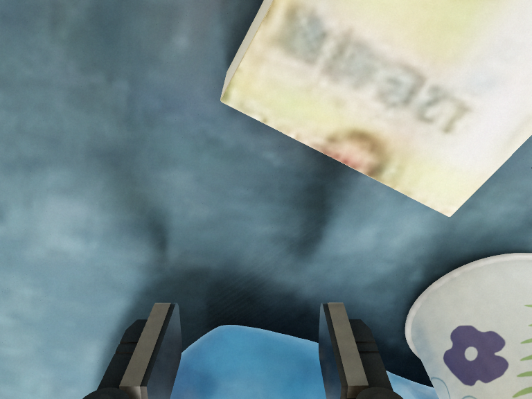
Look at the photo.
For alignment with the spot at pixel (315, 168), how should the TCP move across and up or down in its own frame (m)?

Move the gripper 0.021 meters to the right and 0.049 meters up.

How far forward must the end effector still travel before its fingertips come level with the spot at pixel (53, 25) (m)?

Roughly 0.009 meters ahead of the tips.

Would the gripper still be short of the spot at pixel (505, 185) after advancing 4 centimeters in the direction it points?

No.

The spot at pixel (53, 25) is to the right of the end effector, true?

No.

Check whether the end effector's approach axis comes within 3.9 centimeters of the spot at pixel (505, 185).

No.

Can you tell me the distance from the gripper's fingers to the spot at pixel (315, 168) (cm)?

About 5.7 centimeters.

